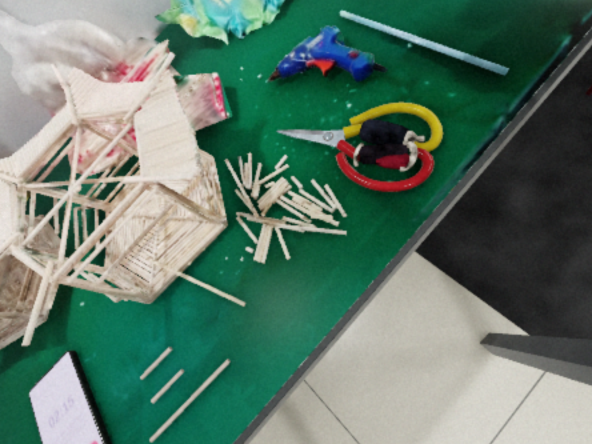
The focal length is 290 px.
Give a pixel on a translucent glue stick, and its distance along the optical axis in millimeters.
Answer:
(483,63), 319 millimeters

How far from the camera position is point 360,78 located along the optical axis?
366 millimetres

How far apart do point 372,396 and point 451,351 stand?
278 millimetres

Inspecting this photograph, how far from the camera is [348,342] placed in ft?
3.198

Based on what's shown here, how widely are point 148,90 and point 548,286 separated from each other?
1091 millimetres

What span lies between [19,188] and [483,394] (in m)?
1.105

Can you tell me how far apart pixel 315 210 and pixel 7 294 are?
1.655 feet

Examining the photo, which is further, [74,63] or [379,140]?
[74,63]

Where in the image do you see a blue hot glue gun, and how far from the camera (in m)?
[316,54], 0.385 m

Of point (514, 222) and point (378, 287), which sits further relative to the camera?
point (514, 222)

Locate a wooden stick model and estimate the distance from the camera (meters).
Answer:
(174, 242), 0.385 meters

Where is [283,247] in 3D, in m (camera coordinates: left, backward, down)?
(0.013, -0.331, 0.029)

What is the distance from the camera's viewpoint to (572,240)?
85.0 cm

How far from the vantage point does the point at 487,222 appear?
37.17 inches

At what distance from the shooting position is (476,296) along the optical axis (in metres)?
0.891

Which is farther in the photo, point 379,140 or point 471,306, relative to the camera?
point 471,306

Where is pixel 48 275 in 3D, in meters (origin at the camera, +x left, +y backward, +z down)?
(0.230, -0.278, 0.050)

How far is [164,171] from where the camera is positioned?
277 mm

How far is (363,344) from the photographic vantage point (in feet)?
3.139

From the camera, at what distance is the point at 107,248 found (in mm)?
412
